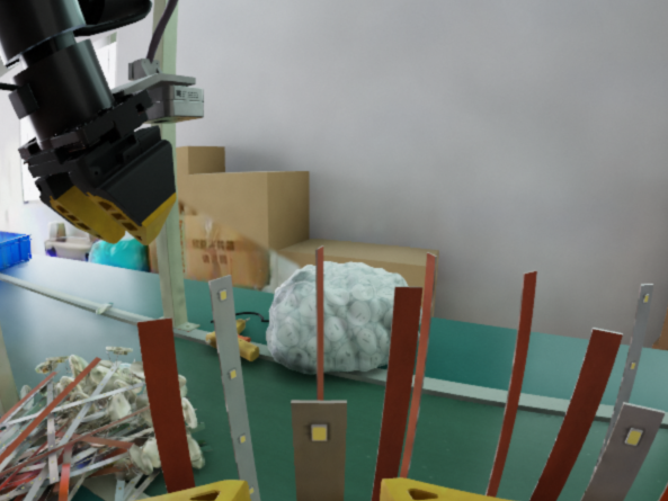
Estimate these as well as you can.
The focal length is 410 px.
TCP move to the surface at 114,142 (L/R, U/D, F/B):
11.6 cm to the left, then 9.3 cm up, then 15.3 cm forward.
the surface at 67,461 distance along gripper axis:
23.3 cm.
the surface at 67,461 side relative to gripper (left/right):
Left.
